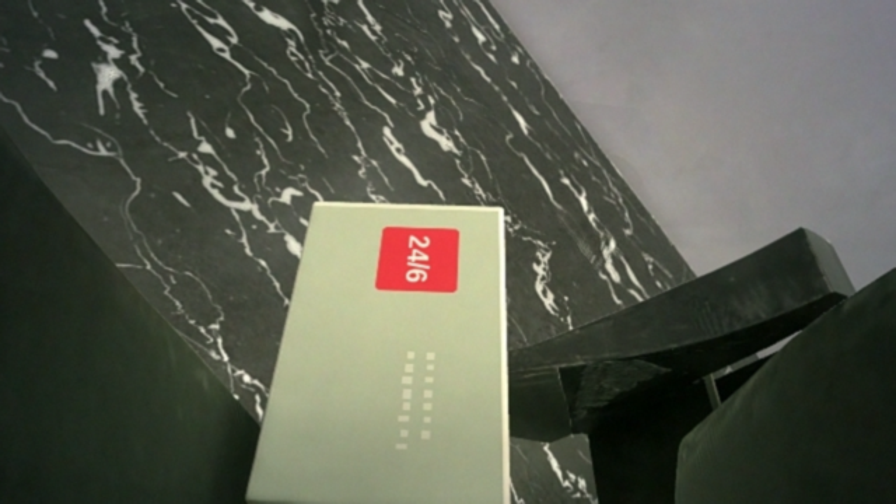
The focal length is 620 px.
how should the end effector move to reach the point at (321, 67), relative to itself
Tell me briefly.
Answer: Shift 92 mm left, 97 mm up and 360 mm forward.
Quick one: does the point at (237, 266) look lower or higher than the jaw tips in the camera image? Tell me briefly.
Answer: In the camera image, the point at (237, 266) appears higher than the jaw tips.
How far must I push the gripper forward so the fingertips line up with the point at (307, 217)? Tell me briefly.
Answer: The point at (307, 217): 263 mm.
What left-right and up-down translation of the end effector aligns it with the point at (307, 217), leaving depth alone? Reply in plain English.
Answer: Needs 84 mm left and 2 mm up to point at the point at (307, 217).
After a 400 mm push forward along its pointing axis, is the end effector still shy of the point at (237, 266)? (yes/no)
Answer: no
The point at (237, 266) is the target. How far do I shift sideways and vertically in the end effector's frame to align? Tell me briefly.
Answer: Go 109 mm left and 17 mm down.
